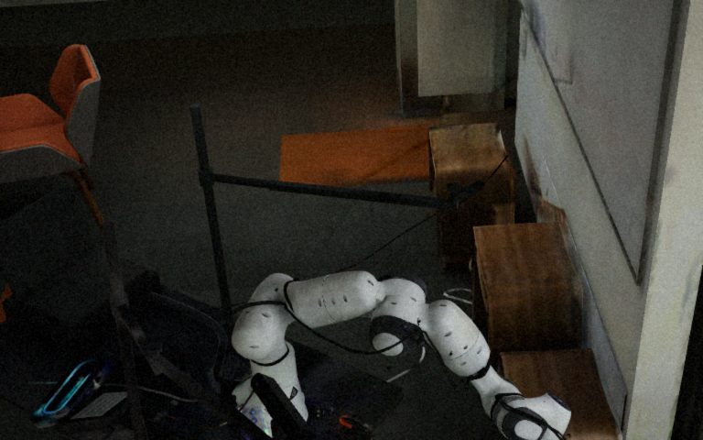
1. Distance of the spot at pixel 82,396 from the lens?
The depth is 254 centimetres.
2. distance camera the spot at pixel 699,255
Depth: 251 centimetres.
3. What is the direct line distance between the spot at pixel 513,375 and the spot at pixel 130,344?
approx 141 centimetres
